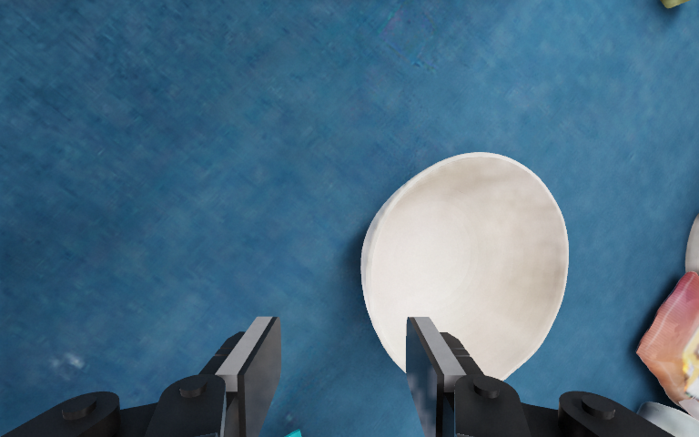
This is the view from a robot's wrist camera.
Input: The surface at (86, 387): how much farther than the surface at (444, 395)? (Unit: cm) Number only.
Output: 9.7
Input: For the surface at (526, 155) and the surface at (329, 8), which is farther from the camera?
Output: surface at (526, 155)
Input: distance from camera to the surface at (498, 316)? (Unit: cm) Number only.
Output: 20.2
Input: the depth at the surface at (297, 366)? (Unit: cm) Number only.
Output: 20.6
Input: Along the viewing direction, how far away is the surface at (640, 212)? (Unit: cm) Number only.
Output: 28.5
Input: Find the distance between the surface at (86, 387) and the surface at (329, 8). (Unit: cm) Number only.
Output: 23.7
